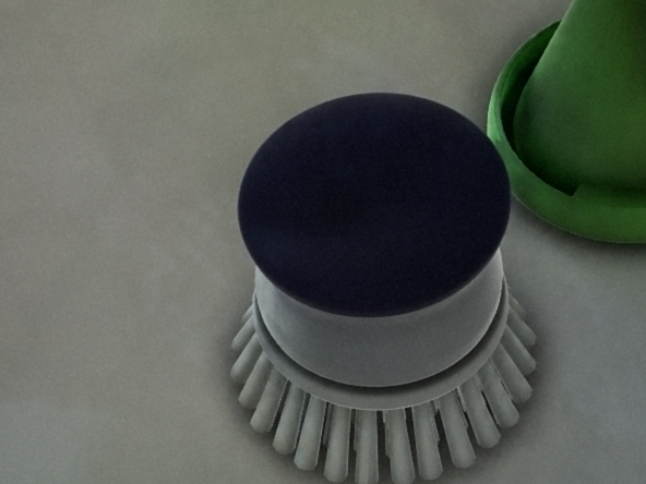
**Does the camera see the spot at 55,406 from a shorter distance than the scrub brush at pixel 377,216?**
Nope.

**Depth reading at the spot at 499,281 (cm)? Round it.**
About 47 centimeters.

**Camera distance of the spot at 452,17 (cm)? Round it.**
About 57 centimeters.

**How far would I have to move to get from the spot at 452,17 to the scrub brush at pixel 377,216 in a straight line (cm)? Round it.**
About 15 centimeters.

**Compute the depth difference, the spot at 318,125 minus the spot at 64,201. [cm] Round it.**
About -9 centimeters.

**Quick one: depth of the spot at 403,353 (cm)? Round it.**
About 45 centimeters.

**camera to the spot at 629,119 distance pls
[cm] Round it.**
About 51 centimeters.

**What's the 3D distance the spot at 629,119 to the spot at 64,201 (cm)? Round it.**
About 14 centimeters.

